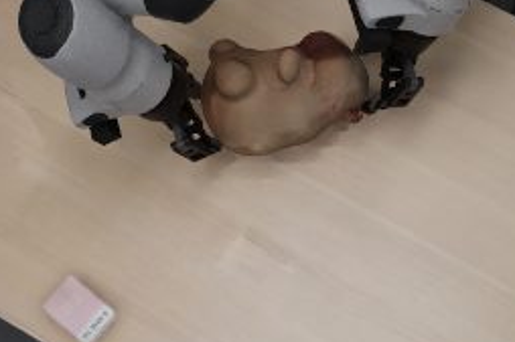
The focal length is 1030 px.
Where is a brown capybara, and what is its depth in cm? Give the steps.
Position in the image: (272, 86)
Edges: (200, 100), (368, 86)
Apparent span = √((368 − 200)² + (100 − 86)²) = 169 px
Actual span ≈ 21.0 cm
Depth = focal length × actual span ÷ apparent span = 1030 × 21.0 ÷ 169 = 128.0 cm
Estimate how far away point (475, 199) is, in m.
1.33
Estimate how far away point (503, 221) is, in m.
1.32
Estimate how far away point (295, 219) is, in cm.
133.1
